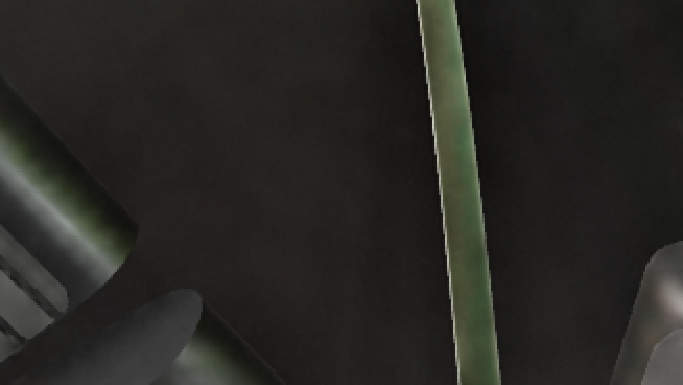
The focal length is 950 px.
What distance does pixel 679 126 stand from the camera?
11.3cm

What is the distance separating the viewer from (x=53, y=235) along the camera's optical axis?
7.7 cm

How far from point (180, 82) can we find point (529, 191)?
1.84 inches

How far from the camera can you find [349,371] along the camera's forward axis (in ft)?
0.42

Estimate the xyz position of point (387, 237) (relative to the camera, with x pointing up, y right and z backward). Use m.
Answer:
(-0.006, 0.006, -0.123)

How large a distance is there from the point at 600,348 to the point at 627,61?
0.04 m

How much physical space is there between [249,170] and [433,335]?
3.2 cm

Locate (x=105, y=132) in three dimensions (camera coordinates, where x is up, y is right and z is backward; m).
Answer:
(0.008, -0.031, -0.127)

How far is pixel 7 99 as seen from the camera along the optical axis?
0.249 ft

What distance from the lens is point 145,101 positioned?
0.411ft

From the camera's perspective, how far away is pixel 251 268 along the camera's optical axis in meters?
0.13

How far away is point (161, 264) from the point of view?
129mm

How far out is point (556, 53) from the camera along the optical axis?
0.375ft

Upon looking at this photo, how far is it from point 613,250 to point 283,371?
47 millimetres

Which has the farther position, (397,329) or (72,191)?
(397,329)

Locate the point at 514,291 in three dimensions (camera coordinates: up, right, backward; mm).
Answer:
(-13, 22, -121)

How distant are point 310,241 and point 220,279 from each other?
0.54 inches

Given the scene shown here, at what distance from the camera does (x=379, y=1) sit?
0.384 feet

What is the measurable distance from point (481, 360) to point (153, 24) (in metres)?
0.06
